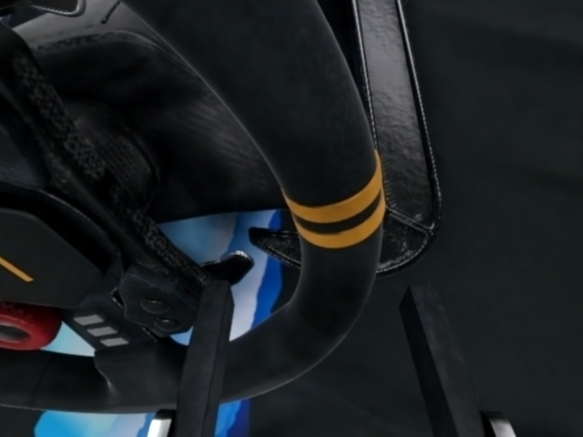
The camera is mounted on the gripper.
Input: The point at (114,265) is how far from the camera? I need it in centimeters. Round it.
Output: About 13 cm from the camera.
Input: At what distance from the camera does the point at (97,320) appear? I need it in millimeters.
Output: The point at (97,320) sits about 150 mm away.
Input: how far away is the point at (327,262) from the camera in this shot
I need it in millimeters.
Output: About 92 mm from the camera.
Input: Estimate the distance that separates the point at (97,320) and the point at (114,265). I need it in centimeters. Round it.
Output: 4 cm or so.
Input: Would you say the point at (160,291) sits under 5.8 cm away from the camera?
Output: No.
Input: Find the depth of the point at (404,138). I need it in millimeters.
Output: Around 223 mm.
